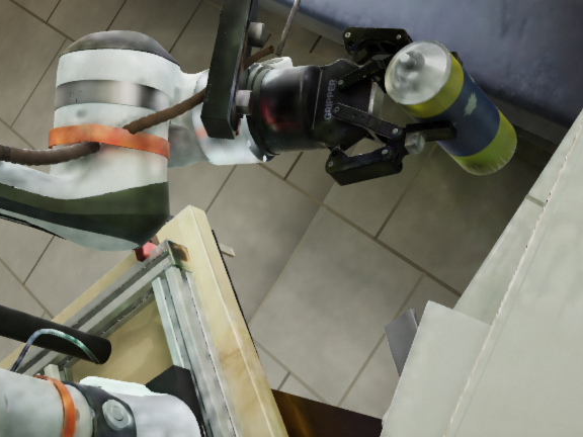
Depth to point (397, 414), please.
Approximately 36 centimetres

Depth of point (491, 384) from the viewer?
Approximately 34 centimetres

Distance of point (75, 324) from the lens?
Approximately 122 centimetres

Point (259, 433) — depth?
Approximately 103 centimetres

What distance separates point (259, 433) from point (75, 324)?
Approximately 33 centimetres

